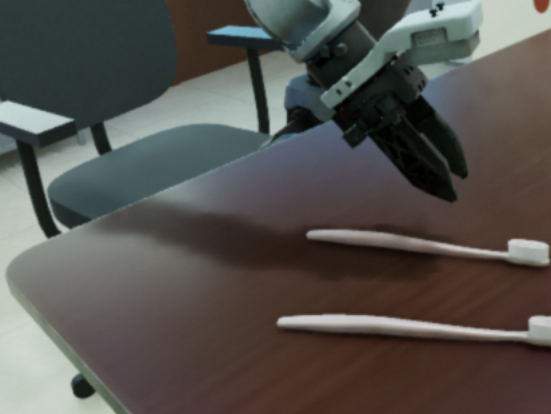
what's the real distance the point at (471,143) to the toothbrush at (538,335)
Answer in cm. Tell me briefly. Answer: That's roughly 33.0 centimeters.
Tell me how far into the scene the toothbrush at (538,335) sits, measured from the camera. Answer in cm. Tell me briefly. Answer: About 42.4 centimeters.
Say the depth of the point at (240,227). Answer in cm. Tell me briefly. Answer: 61.7 centimeters.
